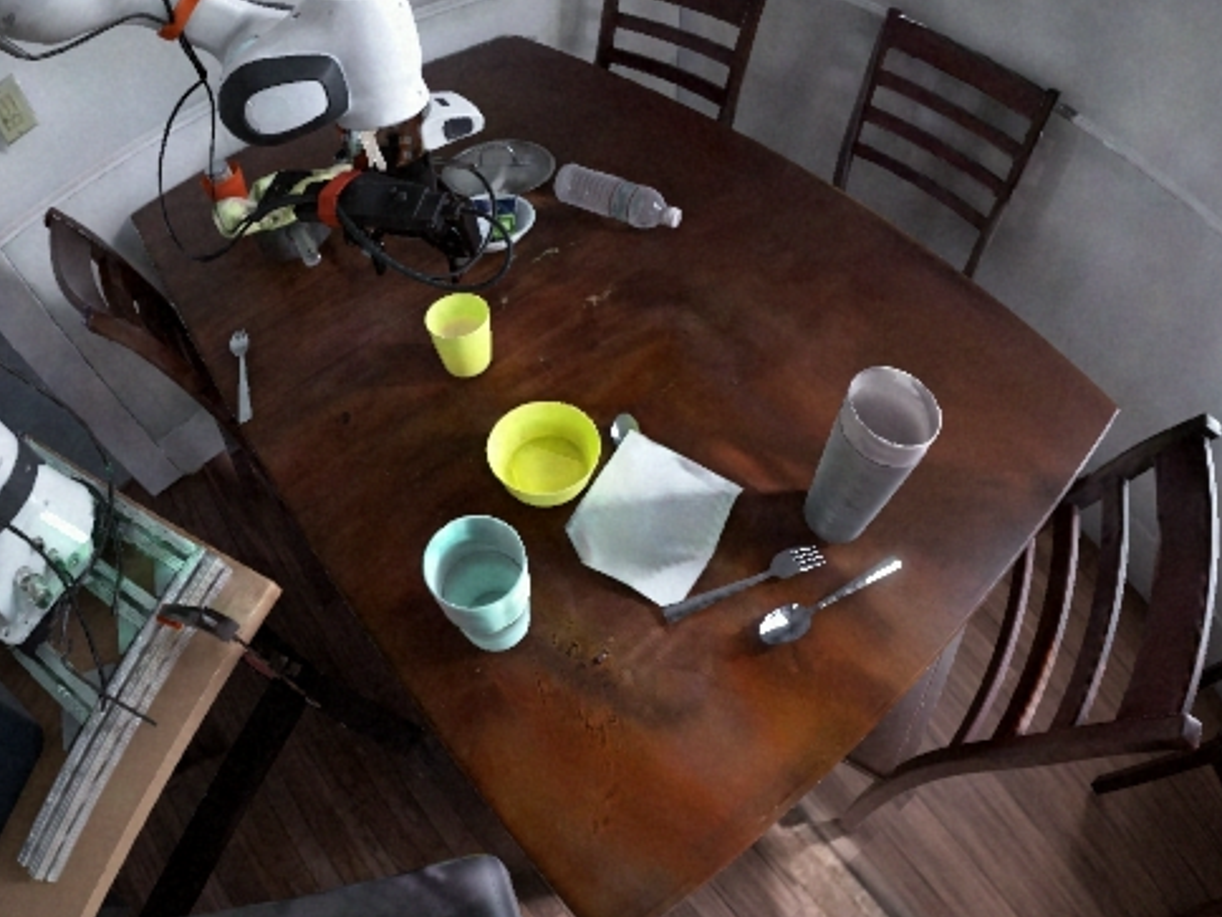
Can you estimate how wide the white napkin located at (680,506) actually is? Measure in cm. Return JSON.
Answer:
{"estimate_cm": 14.9}
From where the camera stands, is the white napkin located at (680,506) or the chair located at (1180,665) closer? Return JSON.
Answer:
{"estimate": "chair"}
